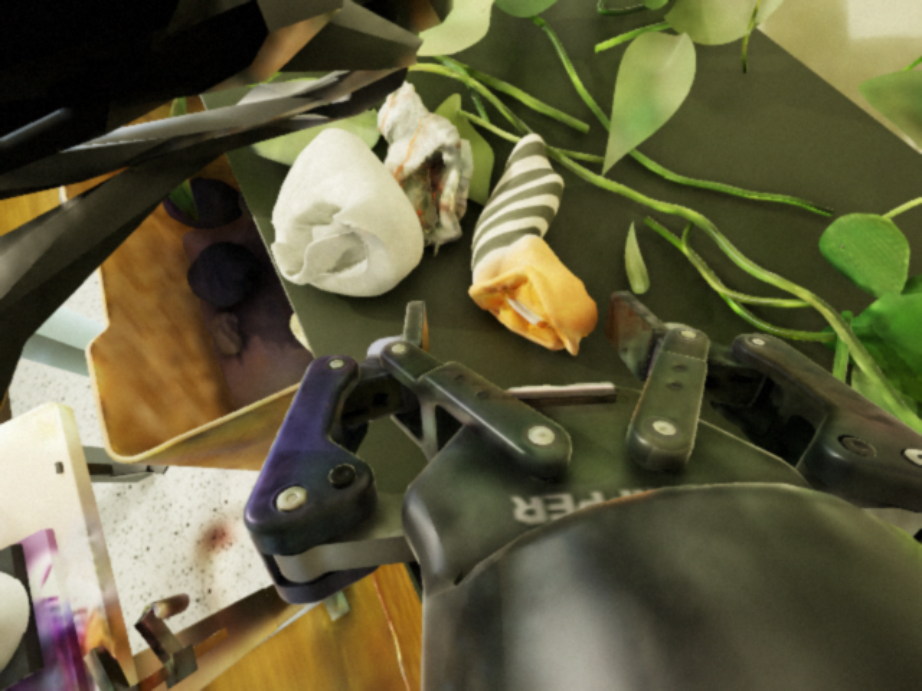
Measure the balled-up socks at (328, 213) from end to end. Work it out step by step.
Physical size ~ 7.9 cm
Edges: (288, 173), (398, 283)
Size in pixels = sqrt((398 - 288)**2 + (283 - 173)**2) = 156 px
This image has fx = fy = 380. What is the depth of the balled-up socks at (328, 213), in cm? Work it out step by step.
Depth = focal length * physical size / size in pixels = 380 * 7.9 / 156 = 19.2 cm
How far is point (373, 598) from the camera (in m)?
1.411
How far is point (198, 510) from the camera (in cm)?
151.4
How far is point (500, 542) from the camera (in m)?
0.065
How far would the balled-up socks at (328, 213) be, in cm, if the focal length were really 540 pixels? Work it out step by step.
Depth = focal length * physical size / size in pixels = 540 * 7.9 / 156 = 27.3 cm
